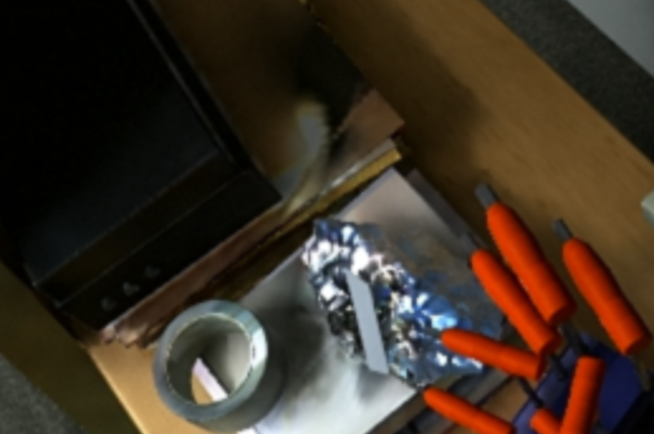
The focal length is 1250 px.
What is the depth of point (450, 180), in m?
1.139
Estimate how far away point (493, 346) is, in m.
0.861
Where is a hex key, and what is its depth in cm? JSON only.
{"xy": [534, 324], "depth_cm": 83.0}
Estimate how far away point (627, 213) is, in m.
1.069
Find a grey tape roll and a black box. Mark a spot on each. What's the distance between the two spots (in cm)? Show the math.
Grey tape roll: at (268, 367), depth ≈ 101.4 cm
Black box: at (127, 162), depth ≈ 103.0 cm
Difference in the image plane ≈ 20.5 cm
Depth difference = 103.0 - 101.4 = 1.6 cm
Distance = sqrt(difference in the image plane^2 + depth difference^2) = sqrt(20.5^2 + 1.6^2) = 20.6 cm
